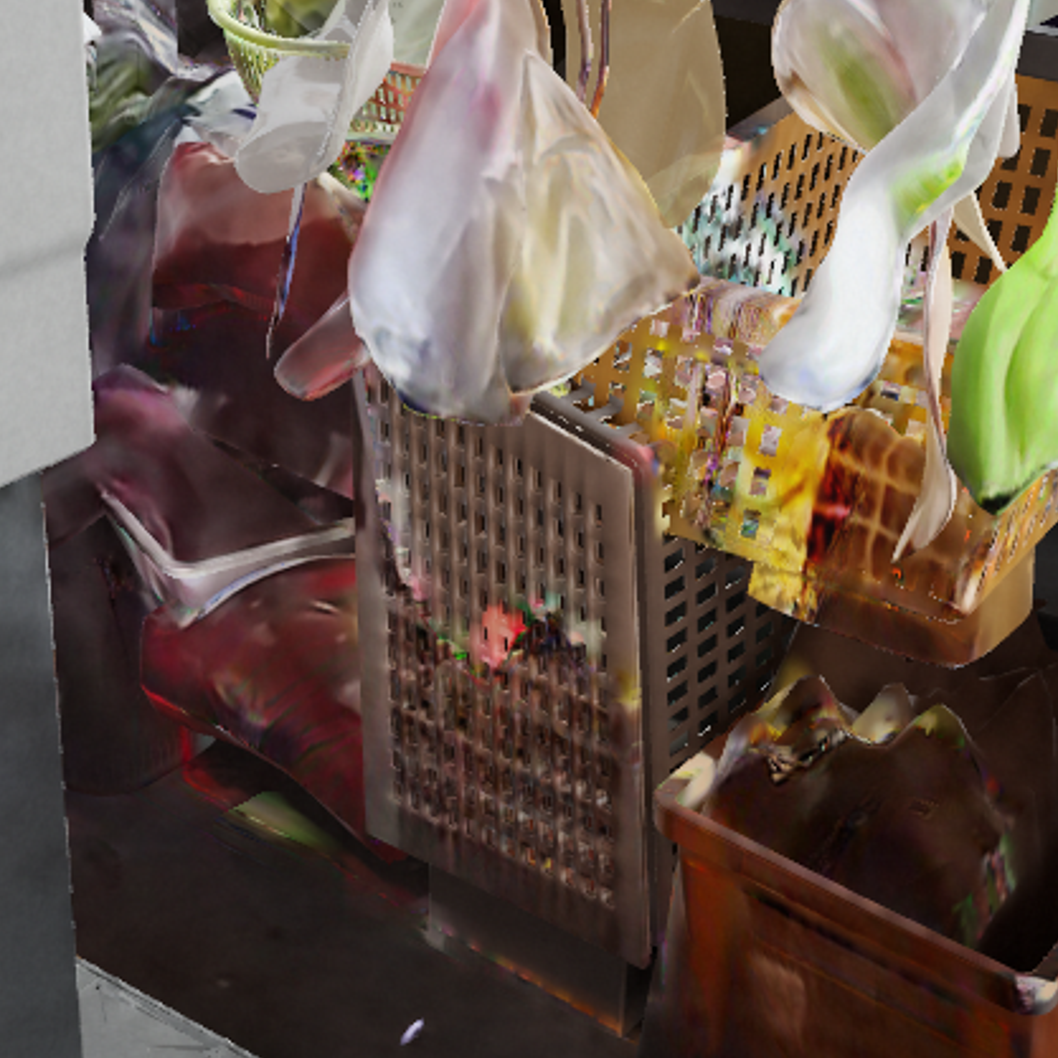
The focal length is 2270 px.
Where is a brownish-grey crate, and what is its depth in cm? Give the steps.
Pixel: (485, 574)
Edge pixels: (355, 564), (730, 723)
Size in pixels = √((730 − 355)² + (723 − 564)²) = 407 px
Actual size ≈ 31.8 cm
Distance = focal length × actual size / size in pixels = 2270 × 31.8 / 407 = 177.4 cm
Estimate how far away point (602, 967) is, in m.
1.93
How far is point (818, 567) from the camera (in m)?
1.56
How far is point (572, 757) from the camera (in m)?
1.71
